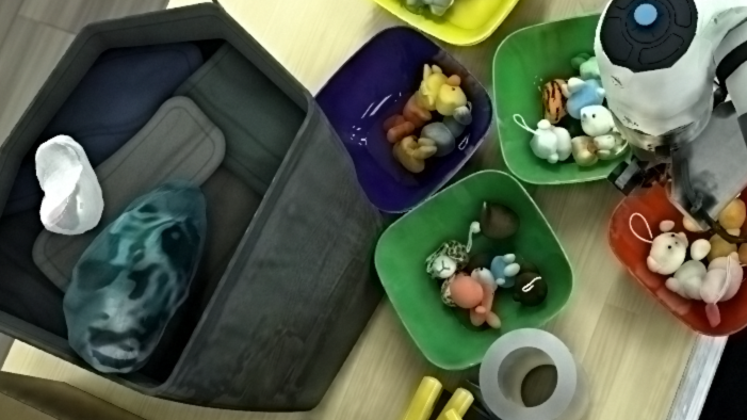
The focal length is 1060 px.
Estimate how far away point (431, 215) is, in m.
1.243
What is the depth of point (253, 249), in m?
1.020
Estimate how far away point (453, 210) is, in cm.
125.1
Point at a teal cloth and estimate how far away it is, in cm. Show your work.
Pixel: (115, 313)
Opposite edges: (83, 359), (192, 182)
Size in the image = √((192 - 83)² + (359 - 182)²) = 208 px
True size ≈ 19.9 cm
Depth = focal length · true size / size in the image = 1060 · 19.9 / 208 = 101.4 cm
